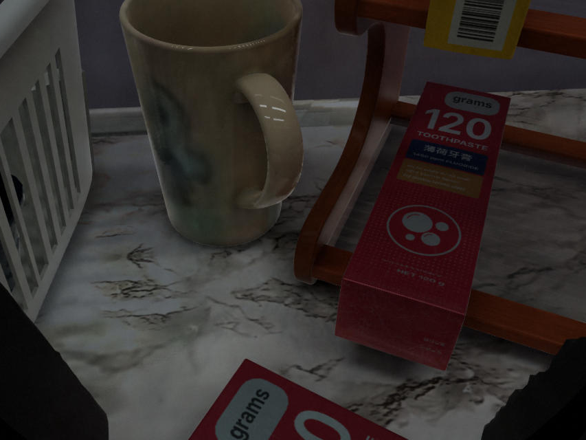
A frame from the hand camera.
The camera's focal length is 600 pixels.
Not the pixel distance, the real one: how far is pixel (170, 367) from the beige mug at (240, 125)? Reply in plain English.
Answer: The distance separating pixel (170, 367) and the beige mug at (240, 125) is roughly 13.1 centimetres.
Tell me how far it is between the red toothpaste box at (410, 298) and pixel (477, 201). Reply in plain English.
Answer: The distance separating the red toothpaste box at (410, 298) and pixel (477, 201) is roughly 8.1 centimetres.
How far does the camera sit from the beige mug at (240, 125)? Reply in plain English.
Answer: The distance from the camera to the beige mug at (240, 125) is 30.8 centimetres.
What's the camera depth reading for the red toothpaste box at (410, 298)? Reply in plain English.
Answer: The camera is separated from the red toothpaste box at (410, 298) by 26.4 centimetres.
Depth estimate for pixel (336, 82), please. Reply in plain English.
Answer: The depth of pixel (336, 82) is 49.8 centimetres.
